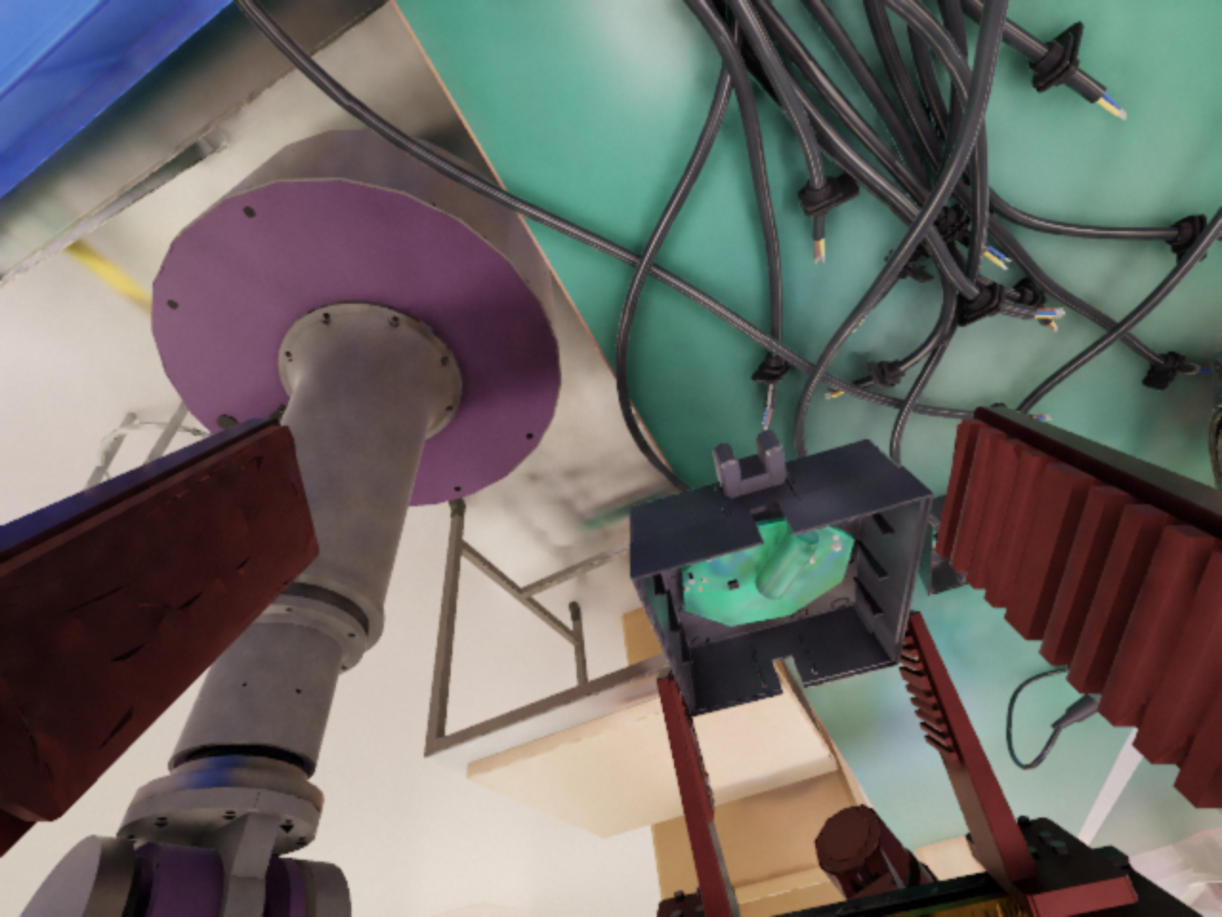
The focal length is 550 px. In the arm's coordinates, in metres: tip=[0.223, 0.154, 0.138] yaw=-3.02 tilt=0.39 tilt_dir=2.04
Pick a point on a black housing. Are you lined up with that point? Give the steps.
Black housing: at (823, 524)
Spot straight below the gripper: (554, 155)
Offset right in the image ~ 0.049 m
Offset up in the image ~ -0.042 m
Image right, in the arm's axes = (cos(yaw), sin(yaw)) = (cos(-3.02), sin(-3.02)) = (-0.993, -0.121)
Image up, in the arm's axes = (-sin(yaw), cos(yaw)) = (0.121, -0.993)
Move = offset right * image right + offset up * image up = 0.049 * (-0.993, -0.121) + (-0.042) * (0.121, -0.993) = (-0.054, 0.036) m
Target = tip + move = (0.223, 0.154) + (-0.054, 0.036) = (0.169, 0.190) m
Length of the move = sqrt((-0.054)**2 + 0.036**2) = 0.065 m
Lined up (within 0.02 m)? 0.065 >= 0.02, so no
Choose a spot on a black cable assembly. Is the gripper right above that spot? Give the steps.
Black cable assembly: at (932, 149)
Spot straight below the gripper: (554, 155)
Offset right in the image ~ 0.155 m
Offset up in the image ~ -0.006 m
Image right, in the arm's axes = (cos(yaw), sin(yaw)) = (cos(-3.02), sin(-3.02)) = (-0.993, -0.121)
Image up, in the arm's axes = (-sin(yaw), cos(yaw)) = (0.121, -0.993)
Move = offset right * image right + offset up * image up = 0.155 * (-0.993, -0.121) + (-0.006) * (0.121, -0.993) = (-0.155, -0.013) m
Target = tip + move = (0.223, 0.154) + (-0.155, -0.013) = (0.068, 0.141) m
Length of the move = sqrt((-0.155)**2 + (-0.013)**2) = 0.156 m
Lined up (within 0.02 m)? 0.156 >= 0.02, so no
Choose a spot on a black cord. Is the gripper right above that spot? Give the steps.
Black cord: at (896, 367)
Spot straight below the gripper: (554, 155)
Offset right in the image ~ 0.164 m
Offset up in the image ~ -0.103 m
Image right, in the arm's axes = (cos(yaw), sin(yaw)) = (cos(-3.02), sin(-3.02)) = (-0.993, -0.121)
Image up, in the arm's axes = (-sin(yaw), cos(yaw)) = (0.121, -0.993)
Move = offset right * image right + offset up * image up = 0.164 * (-0.993, -0.121) + (-0.103) * (0.121, -0.993) = (-0.175, 0.082) m
Target = tip + move = (0.223, 0.154) + (-0.175, 0.082) = (0.048, 0.236) m
Length of the move = sqrt((-0.175)**2 + 0.082**2) = 0.193 m
Lined up (within 0.02 m)? 0.193 >= 0.02, so no
